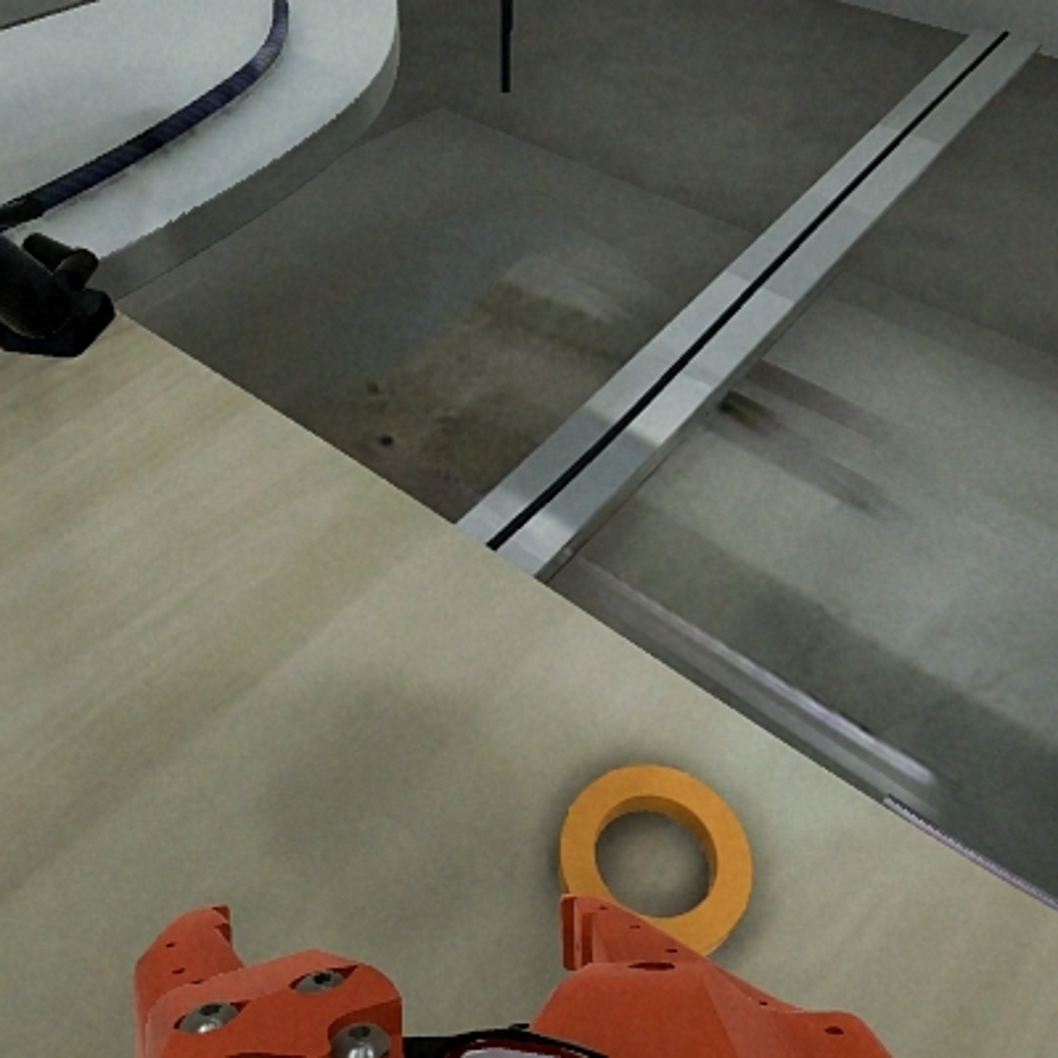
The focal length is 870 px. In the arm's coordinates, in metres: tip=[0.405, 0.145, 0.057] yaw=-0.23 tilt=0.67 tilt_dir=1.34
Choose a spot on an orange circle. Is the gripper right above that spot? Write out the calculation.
Orange circle: pixel (702, 815)
Going straight down, the gripper lands at: (478, 976)
Gap right in the picture ≈ 0.051 m
Gap up in the picture ≈ 0.031 m
Picture right, in the arm's axes = (cos(yaw), sin(yaw)) = (cos(-0.23), sin(-0.23)) = (0.974, -0.228)
Picture up, in the arm's axes = (-sin(yaw), cos(yaw)) = (0.228, 0.974)
Move = gap right · picture right + gap up · picture up = 0.051 · (0.974, -0.228) + 0.031 · (0.228, 0.974) = (0.057, 0.019) m
Goal = tip + move = (0.405, 0.145) + (0.057, 0.019) = (0.462, 0.164) m
Length of the move = √(0.057² + 0.019²) = 0.060 m
Lined up (within 0.02 m)? 0.060 ≥ 0.02, so no
